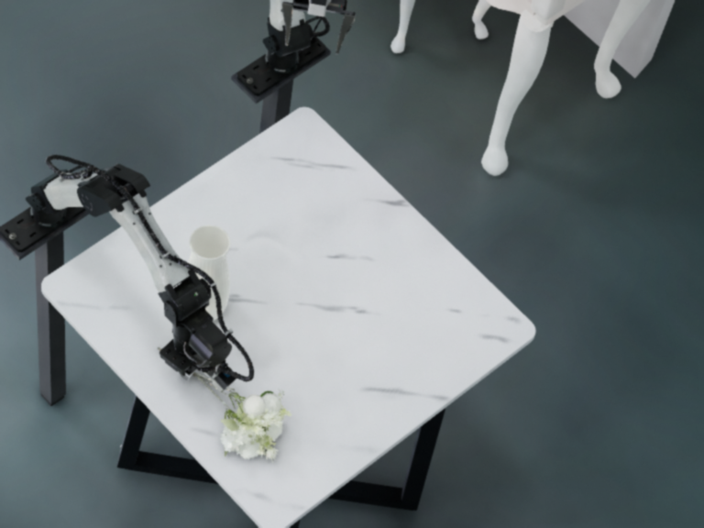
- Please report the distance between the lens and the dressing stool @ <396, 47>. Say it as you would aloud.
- nineteen feet
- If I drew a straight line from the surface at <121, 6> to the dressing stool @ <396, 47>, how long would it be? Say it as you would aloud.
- two feet
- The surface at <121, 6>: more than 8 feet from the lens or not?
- yep
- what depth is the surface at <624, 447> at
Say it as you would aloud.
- eighteen feet
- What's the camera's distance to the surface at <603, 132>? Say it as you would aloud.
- nineteen feet
